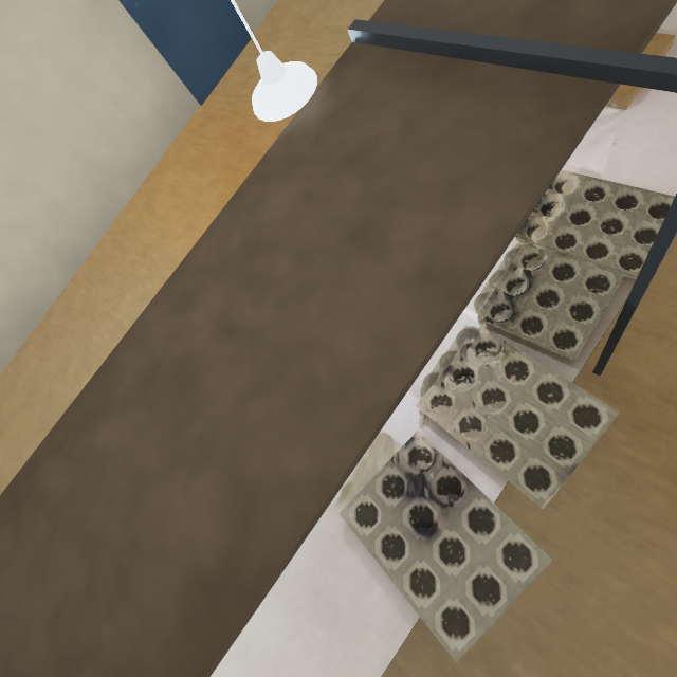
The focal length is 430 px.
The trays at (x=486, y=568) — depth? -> 4.7 ft, roughly.
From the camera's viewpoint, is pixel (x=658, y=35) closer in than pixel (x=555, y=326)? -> nope
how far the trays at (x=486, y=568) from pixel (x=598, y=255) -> Roughly 4.0 ft in a straight line.
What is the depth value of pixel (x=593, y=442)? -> Estimated at 4.7 ft.
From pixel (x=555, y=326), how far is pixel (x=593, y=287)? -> approx 0.7 ft
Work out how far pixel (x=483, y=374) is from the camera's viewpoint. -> Estimated at 5.4 ft.
